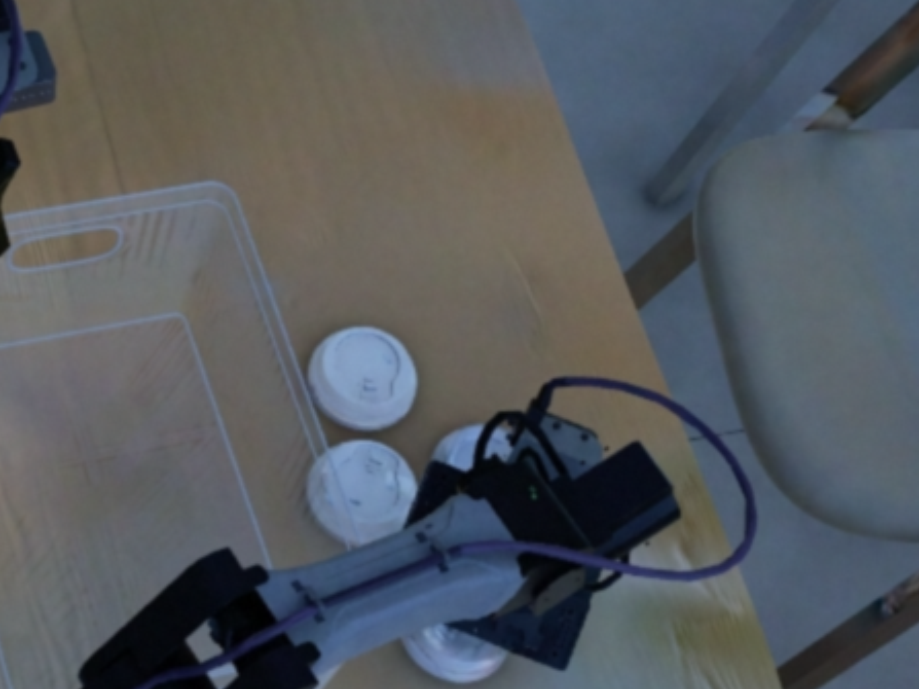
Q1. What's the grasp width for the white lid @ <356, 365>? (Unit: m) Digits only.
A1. 0.08

